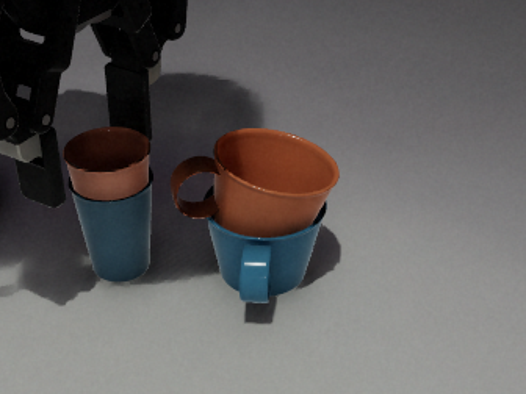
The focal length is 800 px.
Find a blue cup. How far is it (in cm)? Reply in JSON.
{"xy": [129, 252], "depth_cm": 39.1}
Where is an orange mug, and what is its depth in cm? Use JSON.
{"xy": [270, 202], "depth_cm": 34.7}
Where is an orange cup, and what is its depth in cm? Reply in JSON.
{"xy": [121, 164], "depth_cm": 39.4}
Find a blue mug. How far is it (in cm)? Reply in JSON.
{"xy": [281, 258], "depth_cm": 37.0}
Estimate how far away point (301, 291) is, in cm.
39.3
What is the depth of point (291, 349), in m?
0.363
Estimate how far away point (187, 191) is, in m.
0.464
